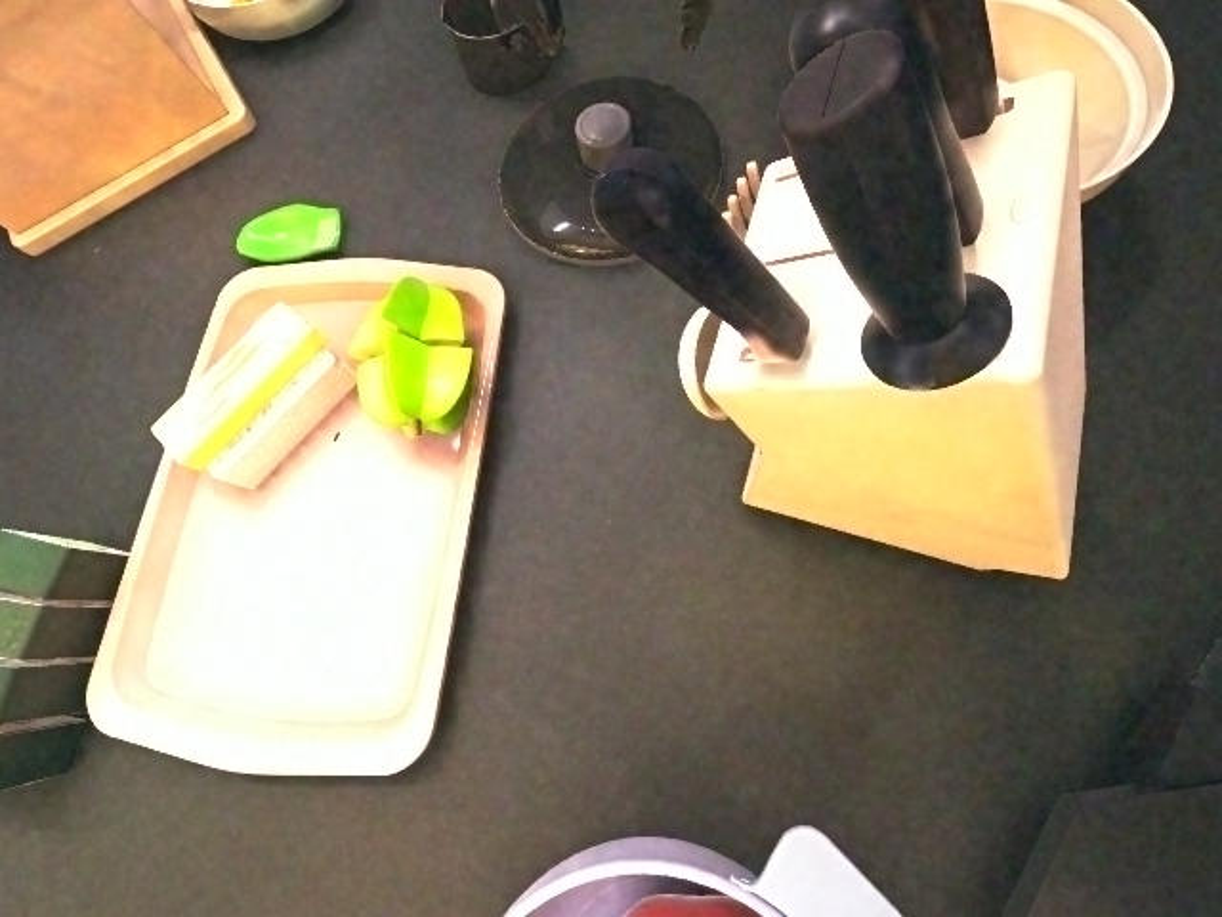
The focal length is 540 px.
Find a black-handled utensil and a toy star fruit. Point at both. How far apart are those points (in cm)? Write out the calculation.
Black-handled utensil: pixel (837, 98), depth ~ 6.0 cm
Toy star fruit: pixel (430, 400), depth ~ 21.5 cm
Difference across the image ~ 9.8 cm
Depth difference = 21.5 - 6.0 = 15.5 cm
Distance = sqrt(difference across the image**2 + depth difference**2) = sqrt(9.8**2 + 15.5**2) = 18.3 cm
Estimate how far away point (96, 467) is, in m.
0.266
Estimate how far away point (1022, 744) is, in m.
0.187
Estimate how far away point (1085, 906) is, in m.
0.148
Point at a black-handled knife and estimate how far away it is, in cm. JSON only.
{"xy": [676, 235], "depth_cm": 8.5}
